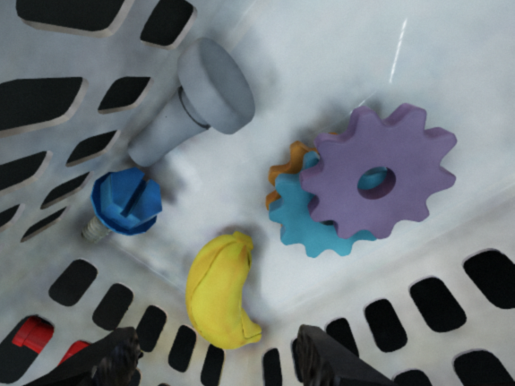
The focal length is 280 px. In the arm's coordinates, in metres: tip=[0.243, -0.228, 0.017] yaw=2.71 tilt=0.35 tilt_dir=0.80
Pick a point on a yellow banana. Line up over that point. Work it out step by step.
Yellow banana: at (203, 307)
Where the gripper would land: (230, 264)
Gap right in the picture ≈ -0.013 m
Gap up in the picture ≈ -0.026 m
Picture right, in the arm's axes = (cos(yaw), sin(yaw)) = (cos(2.71), sin(2.71)) = (-0.908, 0.418)
Picture up, in the arm's axes = (-sin(yaw), cos(yaw)) = (-0.418, -0.908)
Move = gap right * picture right + gap up * picture up = -0.013 * (-0.908, 0.418) + (-0.026) * (-0.418, -0.908) = (0.023, 0.018) m
New position = tip + move = (0.243, -0.228) + (0.023, 0.018) = (0.266, -0.210) m
Length of the move = sqrt(0.023^2 + 0.018^2) = 0.029 m
Lined up before the move (within 0.02 m)? 0.029 >= 0.02, so no
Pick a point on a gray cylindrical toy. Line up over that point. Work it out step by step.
Gray cylindrical toy: at (201, 105)
Where the gripper would land: (230, 264)
Gap right in the picture ≈ -0.009 m
Gap up in the picture ≈ 0.075 m
Picture right, in the arm's axes = (cos(yaw), sin(yaw)) = (cos(2.71), sin(2.71)) = (-0.908, 0.418)
Picture up, in the arm's axes = (-sin(yaw), cos(yaw)) = (-0.418, -0.908)
Move = gap right * picture right + gap up * picture up = -0.009 * (-0.908, 0.418) + 0.075 * (-0.418, -0.908) = (-0.023, -0.072) m
New position = tip + move = (0.243, -0.228) + (-0.023, -0.072) = (0.220, -0.300) m
Length of the move = sqrt((-0.023)^2 + (-0.072)^2) = 0.076 m
Lined up before the move (within 0.02 m)? 0.076 >= 0.02, so no
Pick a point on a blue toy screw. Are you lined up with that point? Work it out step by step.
Blue toy screw: at (122, 203)
Where the gripper would land: (230, 264)
Gap right in the picture ≈ -0.047 m
Gap up in the picture ≈ 0.033 m
Picture right, in the arm's axes = (cos(yaw), sin(yaw)) = (cos(2.71), sin(2.71)) = (-0.908, 0.418)
Picture up, in the arm's axes = (-sin(yaw), cos(yaw)) = (-0.418, -0.908)
Move = gap right * picture right + gap up * picture up = -0.047 * (-0.908, 0.418) + 0.033 * (-0.418, -0.908) = (0.029, -0.050) m
New position = tip + move = (0.243, -0.228) + (0.029, -0.050) = (0.272, -0.278) m
Length of the move = sqrt(0.029^2 + (-0.050)^2) = 0.058 m
Lined up (within 0.02 m)? 0.058 >= 0.02, so no
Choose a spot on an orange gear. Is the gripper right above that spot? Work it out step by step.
Orange gear: at (296, 165)
Where the gripper would land: (230, 264)
Gap right in the picture ≈ 0.027 m
Gap up in the picture ≈ 0.047 m
Picture right, in the arm's axes = (cos(yaw), sin(yaw)) = (cos(2.71), sin(2.71)) = (-0.908, 0.418)
Picture up, in the arm's axes = (-sin(yaw), cos(yaw)) = (-0.418, -0.908)
Move = gap right * picture right + gap up * picture up = 0.027 * (-0.908, 0.418) + 0.047 * (-0.418, -0.908) = (-0.044, -0.031) m
New position = tip + move = (0.243, -0.228) + (-0.044, -0.031) = (0.199, -0.259) m
Length of the move = sqrt((-0.044)^2 + (-0.031)^2) = 0.054 m
Lined up (within 0.02 m)? 0.054 >= 0.02, so no
